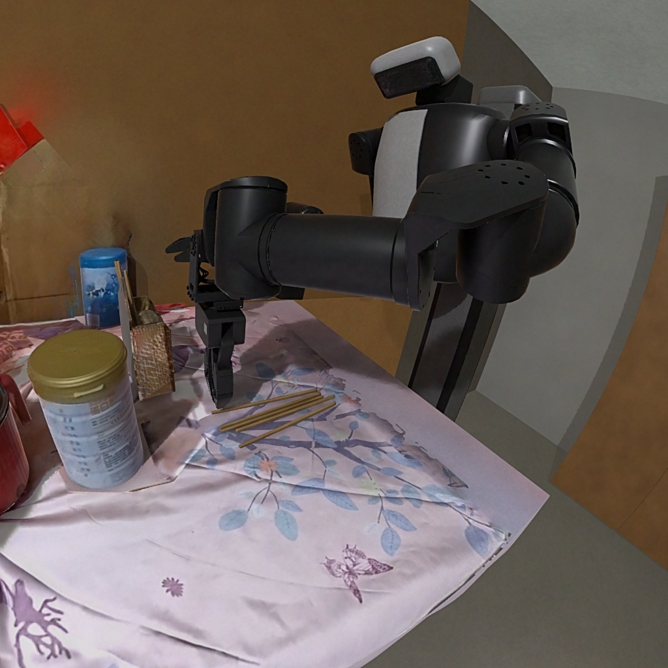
- Quick one: depth of the gold-lidded tin seen at x=107, y=440? In inches, please. Leave out the unit.
= 12.6
- Between point x=280, y=241 and point x=106, y=276, which is further from where the shot was taken?
= point x=106, y=276
- depth from camera for point x=20, y=396
In inches, please. Leave out the unit.
= 13.3
- Distance of point x=70, y=335 from the lens? In inches, please. Leave out the unit.
= 13.4
